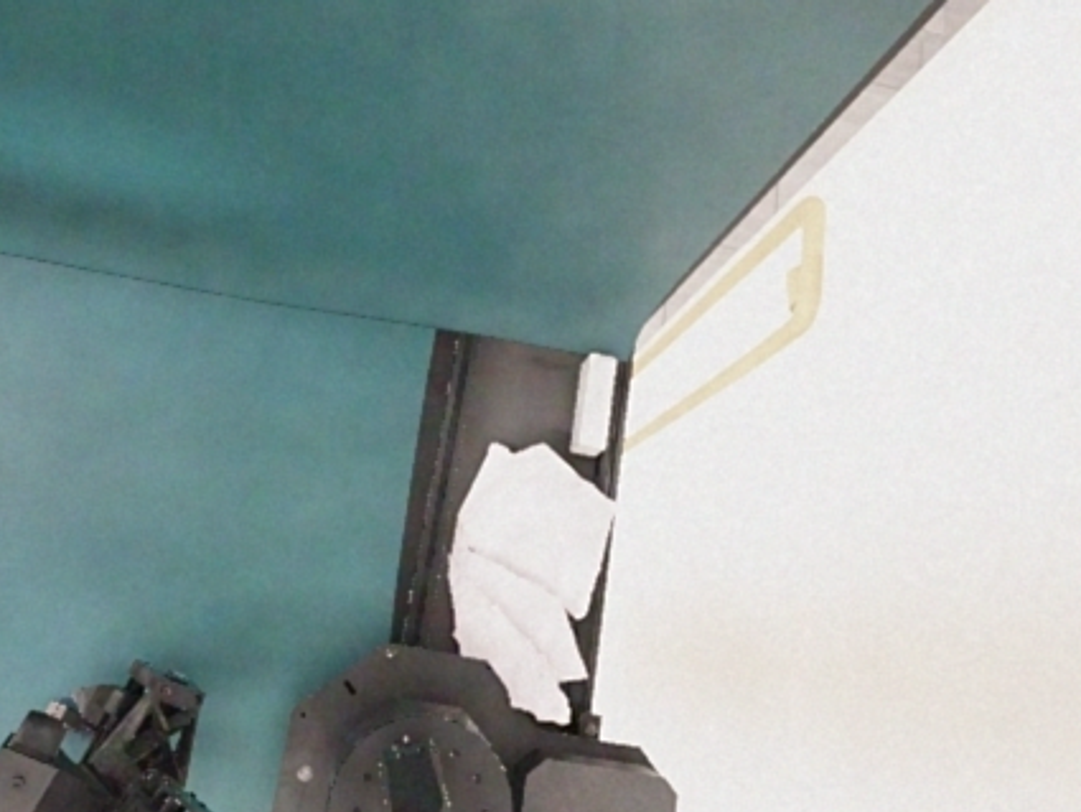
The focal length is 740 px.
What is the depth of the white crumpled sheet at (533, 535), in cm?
62.2
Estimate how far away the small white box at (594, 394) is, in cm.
68.7
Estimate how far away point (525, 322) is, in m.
0.661
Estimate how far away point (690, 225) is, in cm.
51.0
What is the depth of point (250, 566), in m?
0.628
